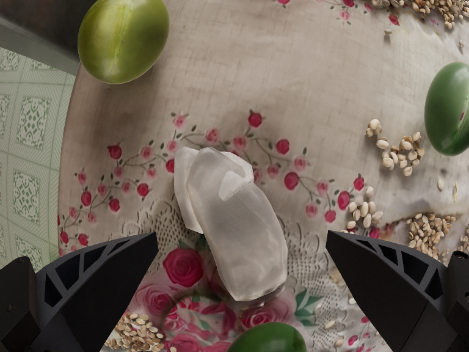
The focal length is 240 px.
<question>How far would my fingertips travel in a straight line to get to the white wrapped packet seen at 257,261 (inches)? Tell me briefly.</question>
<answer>Around 1.6 in, I'd say.</answer>
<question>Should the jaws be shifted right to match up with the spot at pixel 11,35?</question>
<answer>no</answer>
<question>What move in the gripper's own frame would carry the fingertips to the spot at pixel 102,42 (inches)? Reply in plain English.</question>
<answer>3.1 in to the left, 4.5 in up and 0.6 in forward, relative to the hand.</answer>
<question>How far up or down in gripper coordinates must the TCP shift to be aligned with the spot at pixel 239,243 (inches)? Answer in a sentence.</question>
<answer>For the arm to point straight at the spot at pixel 239,243, its up/down shift in the end effector's frame is 0.4 in down.</answer>
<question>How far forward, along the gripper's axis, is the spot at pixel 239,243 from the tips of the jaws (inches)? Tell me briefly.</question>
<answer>1.2 in or so.</answer>
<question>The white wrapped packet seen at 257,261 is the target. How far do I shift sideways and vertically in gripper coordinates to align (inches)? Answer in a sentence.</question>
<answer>To line the gripper up with the white wrapped packet seen at 257,261 in its own frame, it should move 0.4 in to the right and 1.0 in down.</answer>
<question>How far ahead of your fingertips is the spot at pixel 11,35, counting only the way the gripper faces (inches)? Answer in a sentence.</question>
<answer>The spot at pixel 11,35 is 1.4 in ahead.</answer>
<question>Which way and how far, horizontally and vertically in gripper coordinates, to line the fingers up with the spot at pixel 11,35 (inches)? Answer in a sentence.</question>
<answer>Aligning the claw with the spot at pixel 11,35 in the tool frame takes 8.0 in to the left and 6.3 in up.</answer>
